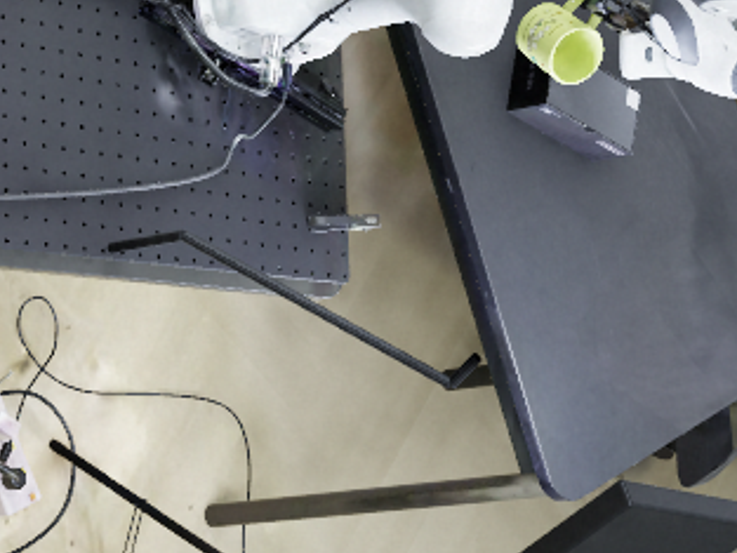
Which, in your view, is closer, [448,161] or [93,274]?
[93,274]

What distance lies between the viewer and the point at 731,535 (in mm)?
3870

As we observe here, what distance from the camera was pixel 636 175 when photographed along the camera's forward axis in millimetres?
4437

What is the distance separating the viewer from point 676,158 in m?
4.514

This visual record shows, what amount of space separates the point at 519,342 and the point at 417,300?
96.1cm

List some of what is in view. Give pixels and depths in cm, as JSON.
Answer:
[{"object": "black box", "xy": [535, 90], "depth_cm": 420.5}, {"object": "yellow-green cup", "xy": [545, 34], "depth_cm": 406.4}]

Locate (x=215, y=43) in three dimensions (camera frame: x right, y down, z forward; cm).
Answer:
(-19.1, -29.0, 368.2)

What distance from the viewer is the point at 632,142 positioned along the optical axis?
4314 mm

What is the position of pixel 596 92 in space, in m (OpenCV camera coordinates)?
(0.331, -0.266, 4.267)

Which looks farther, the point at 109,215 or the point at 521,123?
the point at 521,123

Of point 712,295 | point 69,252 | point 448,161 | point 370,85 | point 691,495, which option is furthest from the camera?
point 370,85

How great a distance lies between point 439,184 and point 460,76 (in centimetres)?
15.8

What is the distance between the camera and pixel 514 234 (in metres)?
4.214

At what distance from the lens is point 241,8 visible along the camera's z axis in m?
3.676

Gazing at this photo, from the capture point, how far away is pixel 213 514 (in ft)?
15.436

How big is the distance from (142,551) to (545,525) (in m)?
0.974

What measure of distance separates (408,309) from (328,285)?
1.236 metres

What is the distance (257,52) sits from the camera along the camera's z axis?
12.299 feet
